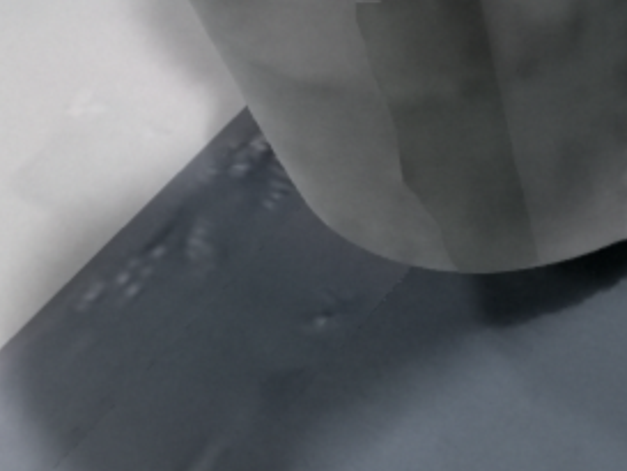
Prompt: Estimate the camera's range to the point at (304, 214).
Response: 34.6 cm

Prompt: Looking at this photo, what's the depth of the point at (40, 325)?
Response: 34.6 cm

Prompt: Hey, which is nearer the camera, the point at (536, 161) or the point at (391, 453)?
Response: the point at (536, 161)

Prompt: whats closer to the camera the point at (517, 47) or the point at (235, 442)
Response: the point at (517, 47)

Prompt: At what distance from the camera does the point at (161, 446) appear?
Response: 30.6 cm

